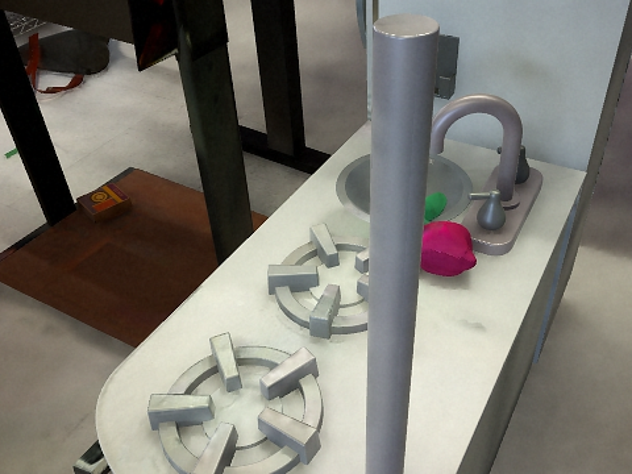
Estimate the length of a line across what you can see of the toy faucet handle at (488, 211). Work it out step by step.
Actual size ≈ 4.4 cm
Edge pixels: (483, 192), (493, 231)
Size in pixels = √((493 − 483)² + (231 − 192)²) = 40 px
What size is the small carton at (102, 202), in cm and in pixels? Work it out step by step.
Actual size ≈ 9.0 cm
Edge pixels: (84, 211), (124, 193)
Size in pixels = √((124 − 84)² + (211 − 193)²) = 44 px
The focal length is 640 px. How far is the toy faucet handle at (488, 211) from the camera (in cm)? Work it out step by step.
Depth = focal length × actual size ÷ size in pixels = 640 × 4.4 ÷ 40 = 70.4 cm
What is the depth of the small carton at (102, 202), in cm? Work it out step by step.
Depth = focal length × actual size ÷ size in pixels = 640 × 9.0 ÷ 44 = 130.9 cm
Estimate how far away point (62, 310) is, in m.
1.186
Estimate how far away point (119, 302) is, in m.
1.184
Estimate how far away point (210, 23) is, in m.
0.863
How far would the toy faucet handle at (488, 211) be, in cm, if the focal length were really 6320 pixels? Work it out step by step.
Depth = focal length × actual size ÷ size in pixels = 6320 × 4.4 ÷ 40 = 695.2 cm
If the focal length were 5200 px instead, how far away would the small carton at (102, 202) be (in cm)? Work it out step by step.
Depth = focal length × actual size ÷ size in pixels = 5200 × 9.0 ÷ 44 = 1063.6 cm
